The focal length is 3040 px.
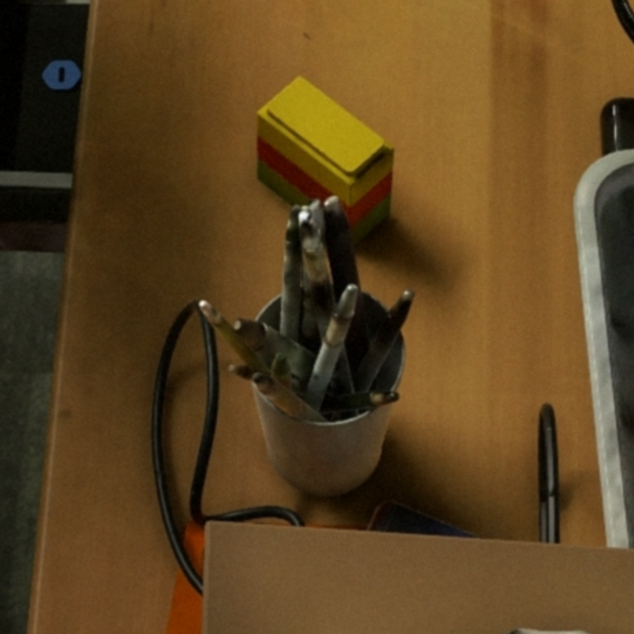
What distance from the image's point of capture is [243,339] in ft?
4.483

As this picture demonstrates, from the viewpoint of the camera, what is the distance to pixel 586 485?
1.463m

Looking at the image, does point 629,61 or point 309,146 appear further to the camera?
point 629,61

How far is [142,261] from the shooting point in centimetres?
152.8

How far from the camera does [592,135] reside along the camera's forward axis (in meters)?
1.572

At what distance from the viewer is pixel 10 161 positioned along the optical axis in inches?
67.09

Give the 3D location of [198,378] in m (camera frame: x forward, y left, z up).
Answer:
(1.492, 0.058, -0.030)

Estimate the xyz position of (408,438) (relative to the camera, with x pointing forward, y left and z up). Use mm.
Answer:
(1476, -44, -59)

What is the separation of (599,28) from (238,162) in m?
0.210

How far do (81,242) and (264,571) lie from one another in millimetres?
473

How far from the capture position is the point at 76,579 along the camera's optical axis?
1433 mm

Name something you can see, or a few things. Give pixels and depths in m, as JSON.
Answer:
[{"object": "striped toy brick", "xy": [309, 184], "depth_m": 1.515}, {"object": "grey cup", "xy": [338, 463], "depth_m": 1.422}]

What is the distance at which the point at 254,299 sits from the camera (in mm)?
1516

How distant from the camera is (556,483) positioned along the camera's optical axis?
1.394 metres

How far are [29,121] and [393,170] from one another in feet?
0.852

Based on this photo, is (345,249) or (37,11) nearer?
(345,249)

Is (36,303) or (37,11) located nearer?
(37,11)

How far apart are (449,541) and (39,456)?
57.81 inches
